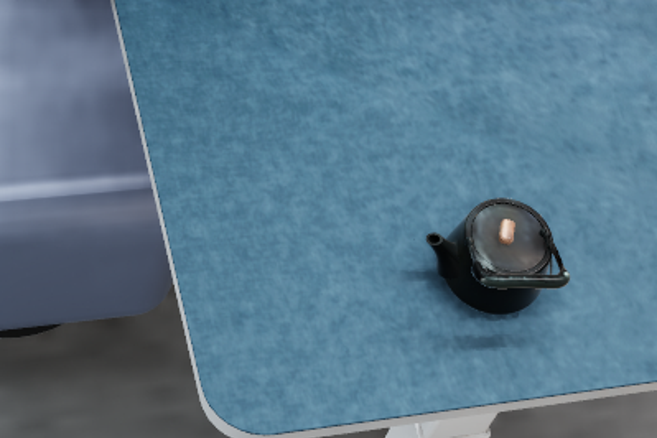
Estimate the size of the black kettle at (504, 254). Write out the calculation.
Actual span ≈ 9.8 cm
Edge pixels: (449, 286), (549, 229)
Apparent span = √((549 − 449)² + (286 − 229)²) = 115 px
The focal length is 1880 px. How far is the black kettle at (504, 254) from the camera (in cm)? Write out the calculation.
Depth = focal length × actual span / apparent span = 1880 × 9.8 / 115 = 160.2 cm
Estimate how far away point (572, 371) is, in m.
1.594
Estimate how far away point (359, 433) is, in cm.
233.6
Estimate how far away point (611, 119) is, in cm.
174.1
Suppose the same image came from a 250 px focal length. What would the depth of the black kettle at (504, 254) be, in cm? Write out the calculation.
Depth = focal length × actual span / apparent span = 250 × 9.8 / 115 = 21.3 cm
